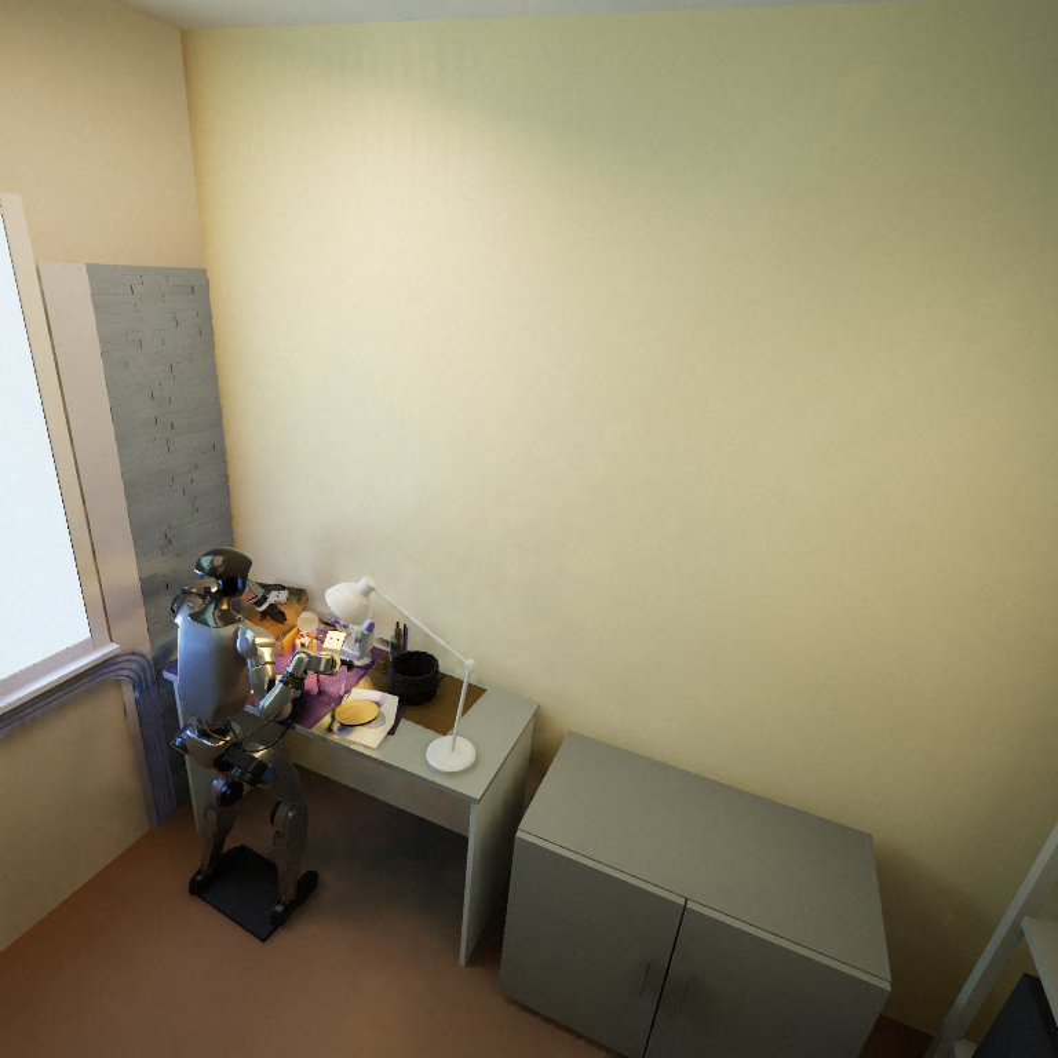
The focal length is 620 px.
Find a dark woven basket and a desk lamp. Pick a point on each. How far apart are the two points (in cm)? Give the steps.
Dark woven basket: pixel (405, 683), depth ≈ 195.3 cm
Desk lamp: pixel (445, 759), depth ≈ 176.9 cm
Offset in the image plane ≈ 22.7 cm
Depth offset = 195.3 - 176.9 = 18.4 cm
Straight-line distance = √(offset in the image plane² + depth offset²) = √(22.7² + 18.4²) = 29.2 cm
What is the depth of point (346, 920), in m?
2.08
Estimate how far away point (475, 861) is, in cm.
183.2
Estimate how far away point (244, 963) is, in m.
1.93
